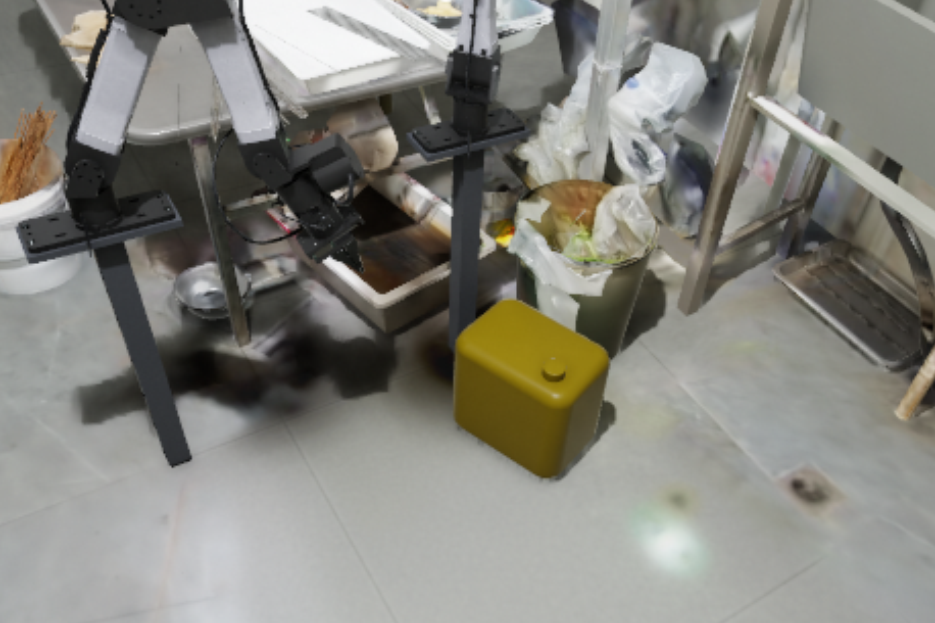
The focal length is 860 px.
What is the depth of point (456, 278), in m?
1.77
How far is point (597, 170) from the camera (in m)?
1.95
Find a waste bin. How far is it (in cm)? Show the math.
Pixel: (593, 307)
Edge pixels: (514, 232), (643, 278)
Span in pixels = √((643 − 514)² + (278 − 232)²) = 137 px
Real span ≈ 28.4 cm
Distance = focal length × real span / span in pixels = 860 × 28.4 / 137 = 178.3 cm
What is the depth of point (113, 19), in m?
1.04
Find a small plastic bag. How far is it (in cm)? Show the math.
Pixel: (652, 172)
Edge pixels: (614, 155), (665, 163)
Span in pixels = √((665 − 614)² + (163 − 155)²) = 52 px
Real span ≈ 11.2 cm
Distance = focal length × real span / span in pixels = 860 × 11.2 / 52 = 185.2 cm
